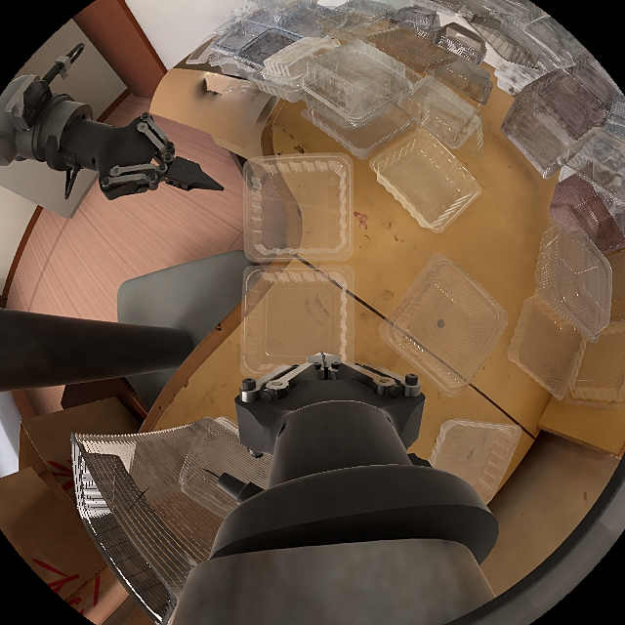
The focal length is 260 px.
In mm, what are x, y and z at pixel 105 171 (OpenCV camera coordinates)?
(-190, -130, 163)

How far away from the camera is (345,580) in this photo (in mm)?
20

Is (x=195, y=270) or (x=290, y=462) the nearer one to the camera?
(x=290, y=462)

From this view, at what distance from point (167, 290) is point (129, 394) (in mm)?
363

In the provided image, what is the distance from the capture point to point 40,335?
247 millimetres

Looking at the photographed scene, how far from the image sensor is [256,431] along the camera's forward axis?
10.5 cm

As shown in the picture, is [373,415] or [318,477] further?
[373,415]

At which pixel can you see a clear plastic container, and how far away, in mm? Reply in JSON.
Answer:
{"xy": [316, 195], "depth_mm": 249}

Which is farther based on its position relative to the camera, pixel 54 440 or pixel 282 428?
pixel 54 440

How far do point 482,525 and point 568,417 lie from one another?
31.1cm

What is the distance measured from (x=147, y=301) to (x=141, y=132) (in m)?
0.760

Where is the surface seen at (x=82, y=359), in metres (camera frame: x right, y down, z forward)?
(-0.409, 0.084, 0.334)

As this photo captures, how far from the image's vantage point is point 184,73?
1.249ft

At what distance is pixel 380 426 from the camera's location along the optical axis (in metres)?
0.077

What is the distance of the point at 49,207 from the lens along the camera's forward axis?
0.955 m

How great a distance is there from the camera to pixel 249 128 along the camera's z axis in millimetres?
371

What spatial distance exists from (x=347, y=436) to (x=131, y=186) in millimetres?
265

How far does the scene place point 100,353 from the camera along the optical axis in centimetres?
38.0
